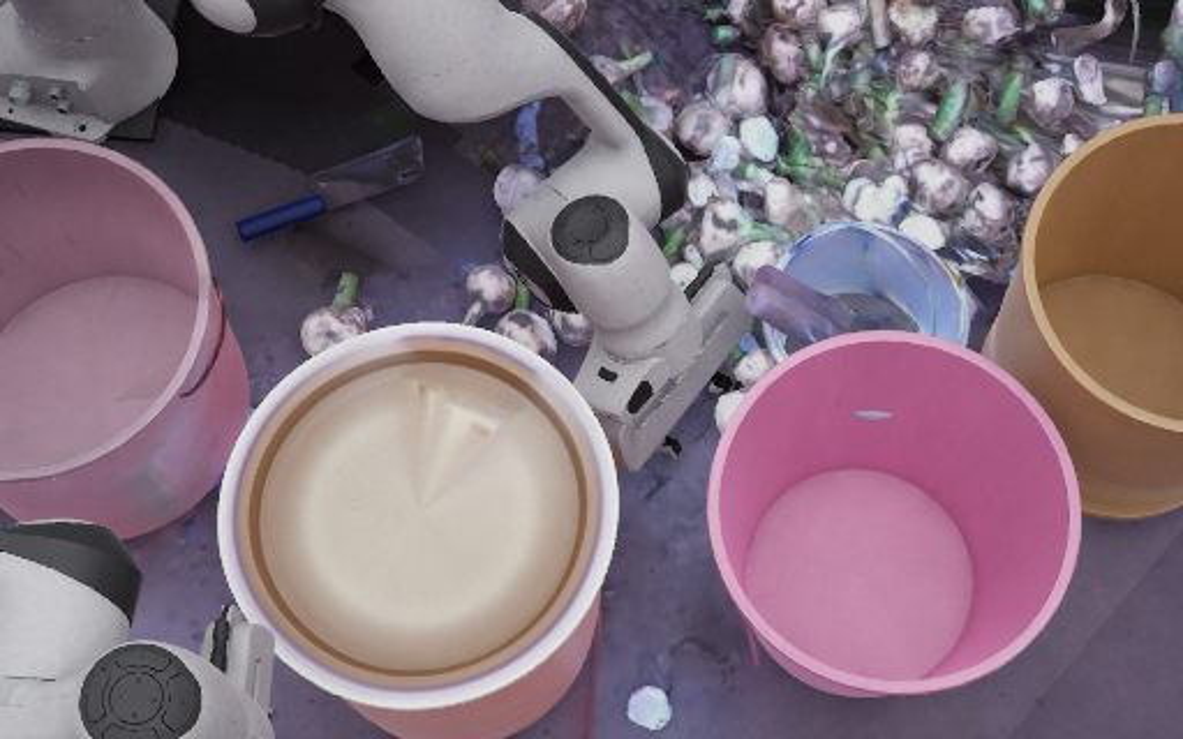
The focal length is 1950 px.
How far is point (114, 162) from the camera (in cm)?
166.7
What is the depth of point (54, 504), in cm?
167.8
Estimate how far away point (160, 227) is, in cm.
175.9
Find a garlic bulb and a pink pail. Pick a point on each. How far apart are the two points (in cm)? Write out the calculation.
Garlic bulb: at (911, 146), depth ≈ 191.1 cm
Pink pail: at (946, 550), depth ≈ 182.7 cm
Difference in the image plane ≈ 38.9 cm
Depth difference = 191.1 − 182.7 = 8.4 cm
Total distance = √(difference in the image plane² + depth difference²) = √(38.9² + 8.4²) = 39.8 cm
